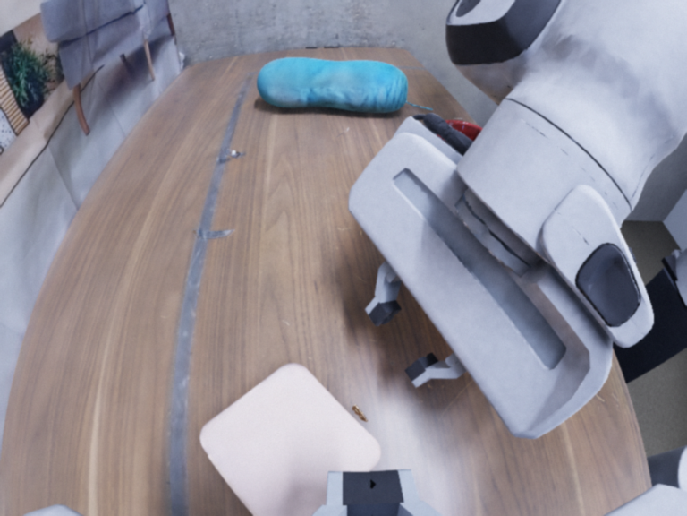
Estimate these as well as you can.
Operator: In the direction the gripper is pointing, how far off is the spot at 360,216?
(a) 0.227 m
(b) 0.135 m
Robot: b
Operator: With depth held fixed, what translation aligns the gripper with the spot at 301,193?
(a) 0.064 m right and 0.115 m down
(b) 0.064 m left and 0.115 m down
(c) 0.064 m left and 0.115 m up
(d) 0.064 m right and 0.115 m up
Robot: c
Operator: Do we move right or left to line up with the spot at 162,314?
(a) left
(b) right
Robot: a
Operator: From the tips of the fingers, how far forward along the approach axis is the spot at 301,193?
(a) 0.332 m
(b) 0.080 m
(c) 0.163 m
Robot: a
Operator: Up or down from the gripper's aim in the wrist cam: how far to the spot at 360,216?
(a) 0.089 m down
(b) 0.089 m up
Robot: b
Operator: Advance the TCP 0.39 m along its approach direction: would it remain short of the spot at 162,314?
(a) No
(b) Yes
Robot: a
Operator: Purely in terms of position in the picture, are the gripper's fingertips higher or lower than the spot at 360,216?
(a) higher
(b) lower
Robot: b
